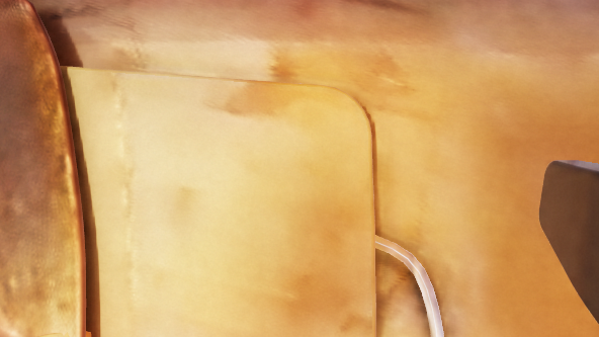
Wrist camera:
Query: I'd like to know the distance between the surface at [0, 113] and the surface at [69, 223].
1. 13 cm 2. 6 cm
Result: 2. 6 cm
Query: The surface at [436, 12] to the surface at [296, 234], how far?
1. 7 cm 2. 71 cm 3. 16 cm 4. 33 cm
Result: 3. 16 cm
Query: Work out how far the surface at [255, 10] is from the camera's viewpoint.
1. 39 cm 2. 21 cm 3. 72 cm
Result: 1. 39 cm
